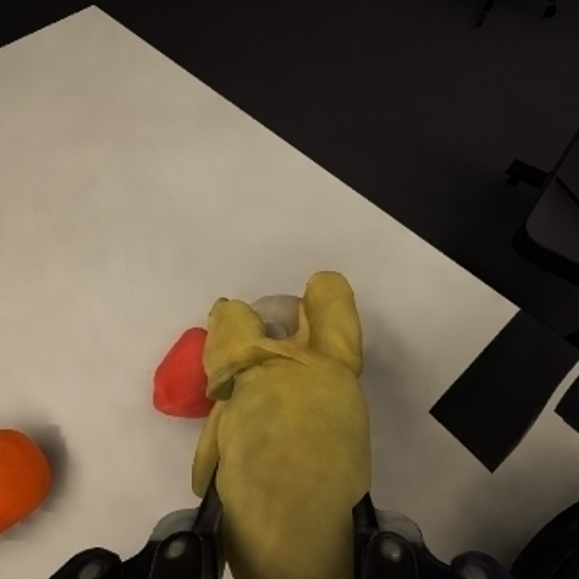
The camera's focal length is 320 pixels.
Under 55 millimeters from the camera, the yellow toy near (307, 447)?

no

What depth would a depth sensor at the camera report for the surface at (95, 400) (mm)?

218 millimeters

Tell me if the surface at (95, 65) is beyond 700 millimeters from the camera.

no

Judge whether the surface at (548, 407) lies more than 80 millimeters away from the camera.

yes

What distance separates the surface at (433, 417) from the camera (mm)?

199 millimeters

